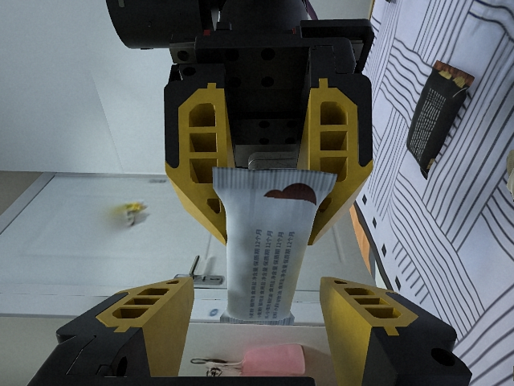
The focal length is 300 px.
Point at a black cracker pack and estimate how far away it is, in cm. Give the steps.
Pixel: (441, 100)
Endpoints: (414, 157), (456, 68)
Size in the image = sqrt((456 - 414)^2 + (157 - 68)^2) = 98 px
True size ≈ 9.7 cm
Distance = focal length * true size / size in the image = 300 * 9.7 / 98 = 29.7 cm
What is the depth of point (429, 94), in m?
0.303
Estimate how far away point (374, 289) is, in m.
0.129
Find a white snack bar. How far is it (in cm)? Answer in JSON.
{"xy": [254, 284], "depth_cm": 13.2}
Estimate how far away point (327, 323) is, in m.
0.143
